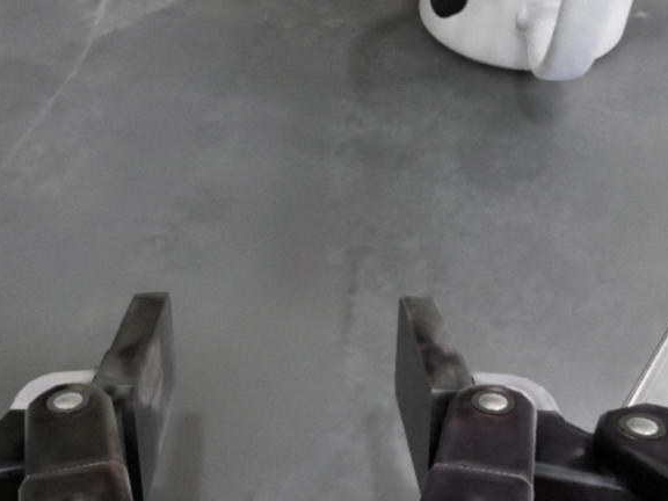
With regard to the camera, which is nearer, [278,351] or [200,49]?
[278,351]

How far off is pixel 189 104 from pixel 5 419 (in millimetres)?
217

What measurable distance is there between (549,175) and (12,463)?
0.745ft

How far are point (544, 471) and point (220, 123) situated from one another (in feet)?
0.74

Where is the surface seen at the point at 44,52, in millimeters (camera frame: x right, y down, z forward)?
(-121, -83, 341)

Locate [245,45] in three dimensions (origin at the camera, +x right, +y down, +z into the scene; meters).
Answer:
(-0.037, -0.086, 0.347)

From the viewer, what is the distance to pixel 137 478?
4.93 inches

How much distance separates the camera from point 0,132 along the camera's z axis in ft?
1.00

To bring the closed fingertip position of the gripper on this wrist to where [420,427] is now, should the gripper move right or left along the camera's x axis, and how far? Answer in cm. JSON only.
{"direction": "right", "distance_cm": 2.3}

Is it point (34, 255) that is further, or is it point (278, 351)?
point (34, 255)

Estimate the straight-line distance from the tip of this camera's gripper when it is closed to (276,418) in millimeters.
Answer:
69

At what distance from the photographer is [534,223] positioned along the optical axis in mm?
277

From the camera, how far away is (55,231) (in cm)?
27.0

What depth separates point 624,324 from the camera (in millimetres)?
249

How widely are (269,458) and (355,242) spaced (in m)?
0.08

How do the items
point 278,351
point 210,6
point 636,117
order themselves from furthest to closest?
point 210,6, point 636,117, point 278,351

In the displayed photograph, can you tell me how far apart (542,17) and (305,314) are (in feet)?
0.50

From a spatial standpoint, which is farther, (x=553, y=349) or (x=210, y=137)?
(x=210, y=137)

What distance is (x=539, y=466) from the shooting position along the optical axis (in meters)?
0.11

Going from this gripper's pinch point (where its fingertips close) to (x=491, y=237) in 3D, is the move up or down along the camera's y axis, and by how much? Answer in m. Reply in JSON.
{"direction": "up", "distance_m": 0.020}

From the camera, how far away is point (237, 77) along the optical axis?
331 mm

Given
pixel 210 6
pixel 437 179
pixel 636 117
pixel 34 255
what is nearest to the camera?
pixel 34 255

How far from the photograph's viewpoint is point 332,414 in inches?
8.85

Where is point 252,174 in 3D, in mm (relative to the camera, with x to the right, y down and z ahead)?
(-29, -27, 291)

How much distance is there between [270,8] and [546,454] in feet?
0.96

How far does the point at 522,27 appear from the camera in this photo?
1.043ft

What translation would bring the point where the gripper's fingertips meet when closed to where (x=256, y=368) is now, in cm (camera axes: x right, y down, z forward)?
(-1.2, 1.7, 7.3)
